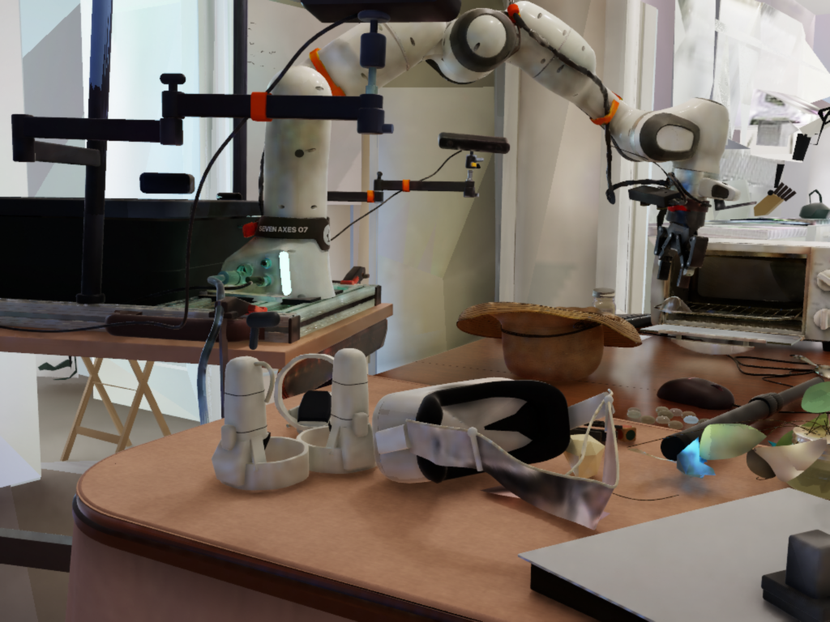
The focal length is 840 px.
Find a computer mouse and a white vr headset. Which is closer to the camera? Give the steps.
Computer mouse: pixel (694, 395), depth ~ 117.7 cm
White vr headset: pixel (533, 431), depth ~ 85.9 cm
Compare the depths: 85.9 < 117.7
Closer to the camera: white vr headset
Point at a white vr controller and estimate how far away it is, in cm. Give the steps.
Position in the image: (250, 455)
Edge pixels: (260, 361), (260, 489)
Span in the image = 489 - 361 = 128 px
True span ~ 12.4 cm
Distance from the camera = focal length * true span / span in the image = 840 * 12.4 / 128 = 81.4 cm
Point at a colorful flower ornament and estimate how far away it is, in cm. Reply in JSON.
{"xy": [805, 454], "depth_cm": 78.4}
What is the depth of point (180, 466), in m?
0.889
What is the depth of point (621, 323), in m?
1.285
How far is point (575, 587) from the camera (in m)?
0.582
